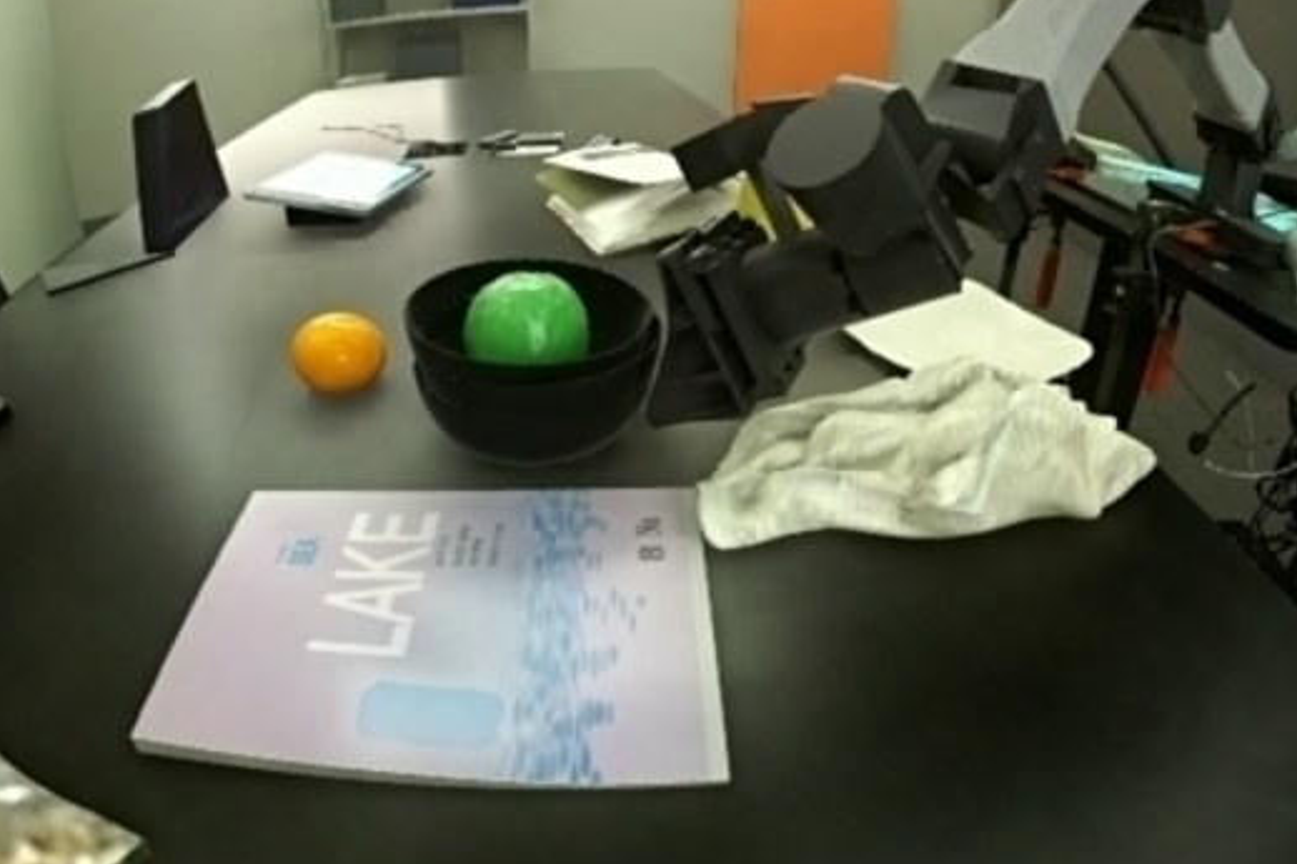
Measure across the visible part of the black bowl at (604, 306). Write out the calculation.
True size ≈ 16.6 cm
Edge pixels: (405, 321), (650, 321)
Size in the image = 650 - 405 = 245 px
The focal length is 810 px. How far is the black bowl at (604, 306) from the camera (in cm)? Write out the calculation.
Distance from the camera = focal length × true size / size in the image = 810 × 16.6 / 245 = 54.9 cm
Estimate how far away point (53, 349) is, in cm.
67.1
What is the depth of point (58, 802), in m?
0.247
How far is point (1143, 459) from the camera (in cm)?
50.7
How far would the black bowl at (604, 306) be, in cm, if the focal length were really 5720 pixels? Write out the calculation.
Distance from the camera = focal length × true size / size in the image = 5720 × 16.6 / 245 = 387.6 cm
